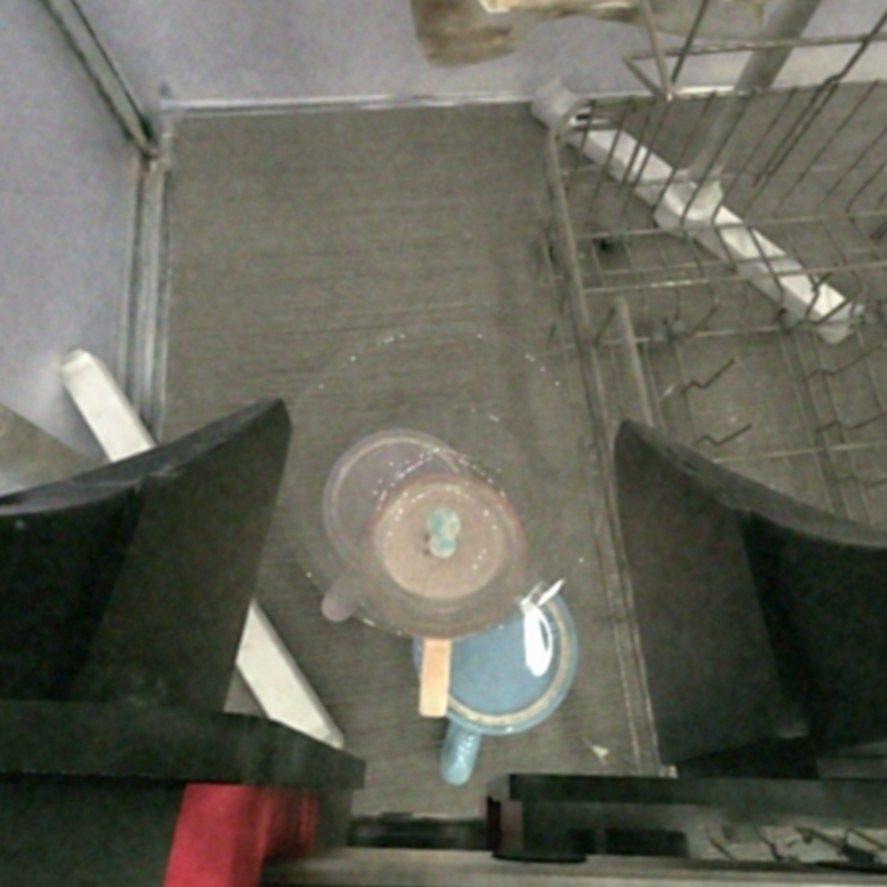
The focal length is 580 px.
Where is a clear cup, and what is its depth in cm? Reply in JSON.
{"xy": [407, 535], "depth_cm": 22.3}
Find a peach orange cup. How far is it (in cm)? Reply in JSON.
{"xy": [429, 686], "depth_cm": 29.7}
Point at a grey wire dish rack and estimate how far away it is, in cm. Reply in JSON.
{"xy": [560, 241], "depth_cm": 38.4}
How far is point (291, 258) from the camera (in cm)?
53.1
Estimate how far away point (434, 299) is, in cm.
52.5
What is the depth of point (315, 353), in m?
0.505
